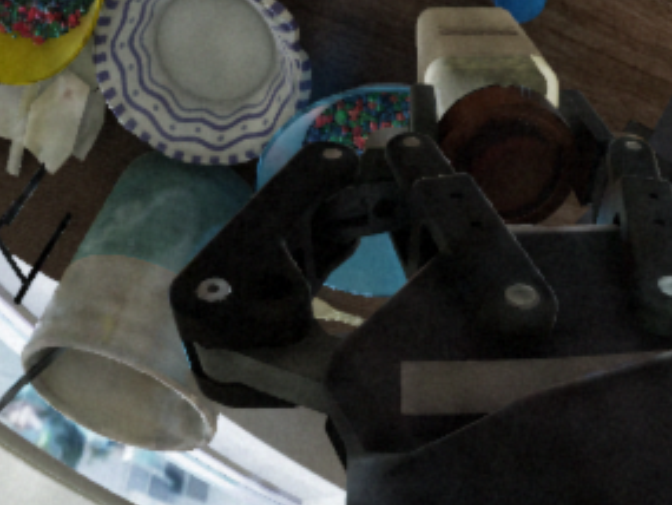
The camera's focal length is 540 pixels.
What's the depth to the yellow bowl at x=10, y=15? Report lengths in mm.
311mm
What's the depth to the patterned small bowl at x=208, y=95? Report lengths in mm.
369mm
What's the depth to the point at x=590, y=166? Report lengths in mm.
130mm
What's the depth to the point at x=67, y=307? Report lengths in mm.
289mm
What's the depth to the point at x=373, y=121? Report lengths in mm.
353mm
What's the depth to the point at x=505, y=281? Report lengths in mm.
79mm
Is the point at x=187, y=326 further away from the camera than the point at x=159, y=88?
No
I want to know how far the point at x=284, y=239 is from the camera. Report lengths in mm.
98mm
